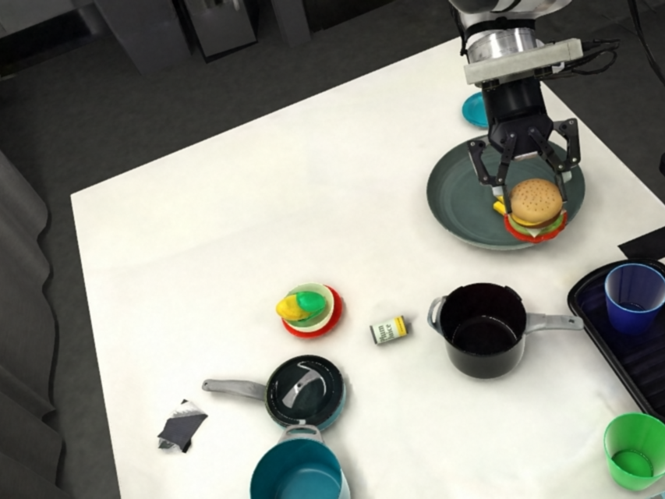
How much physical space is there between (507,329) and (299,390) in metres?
0.309

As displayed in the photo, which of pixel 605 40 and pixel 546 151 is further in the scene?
pixel 546 151

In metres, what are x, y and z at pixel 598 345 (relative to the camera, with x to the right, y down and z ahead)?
(0.356, 0.129, 0.913)

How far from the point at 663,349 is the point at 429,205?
1.334 feet

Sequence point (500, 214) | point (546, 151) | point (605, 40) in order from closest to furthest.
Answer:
point (605, 40) < point (546, 151) < point (500, 214)

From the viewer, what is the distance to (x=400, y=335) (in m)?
1.004

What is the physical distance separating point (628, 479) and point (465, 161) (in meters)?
0.598

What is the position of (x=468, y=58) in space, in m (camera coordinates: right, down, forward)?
(0.180, -0.251, 0.904)

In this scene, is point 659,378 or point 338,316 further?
point 338,316

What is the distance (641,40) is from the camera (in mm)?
767

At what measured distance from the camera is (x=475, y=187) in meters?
1.160

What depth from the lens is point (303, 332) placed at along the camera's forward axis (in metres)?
1.043

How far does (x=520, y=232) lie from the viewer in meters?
0.889

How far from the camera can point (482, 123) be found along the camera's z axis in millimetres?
1245

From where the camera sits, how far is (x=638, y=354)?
0.919m

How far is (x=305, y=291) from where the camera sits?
103.8cm

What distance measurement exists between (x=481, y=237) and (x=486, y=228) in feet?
0.063
